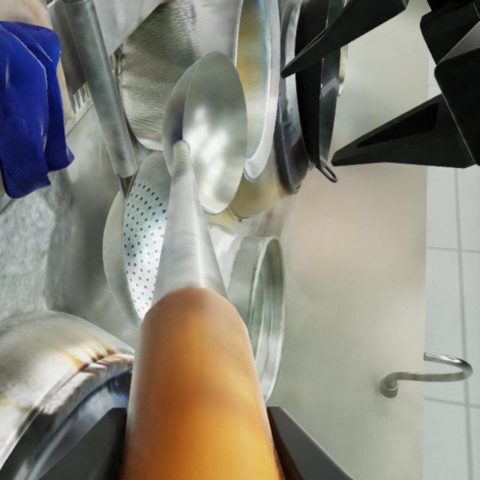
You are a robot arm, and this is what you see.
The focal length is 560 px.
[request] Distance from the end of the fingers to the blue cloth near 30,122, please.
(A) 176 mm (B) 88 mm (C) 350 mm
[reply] C
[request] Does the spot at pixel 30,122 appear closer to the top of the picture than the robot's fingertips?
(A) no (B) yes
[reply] B
